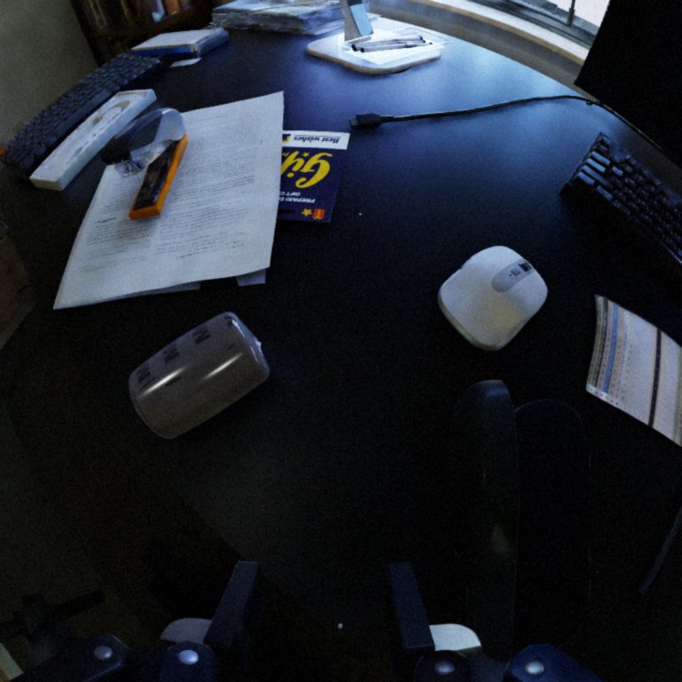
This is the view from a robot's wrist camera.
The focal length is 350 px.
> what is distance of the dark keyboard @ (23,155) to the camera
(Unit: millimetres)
About 312 millimetres.
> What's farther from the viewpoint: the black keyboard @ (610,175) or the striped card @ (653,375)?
The black keyboard.
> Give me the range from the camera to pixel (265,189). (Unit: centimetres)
About 28.6 centimetres.
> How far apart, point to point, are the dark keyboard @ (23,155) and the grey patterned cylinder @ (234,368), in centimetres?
About 51.4 centimetres.
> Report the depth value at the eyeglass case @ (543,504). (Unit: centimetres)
About 14.9 centimetres.
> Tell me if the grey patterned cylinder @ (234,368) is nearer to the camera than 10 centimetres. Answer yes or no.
No.
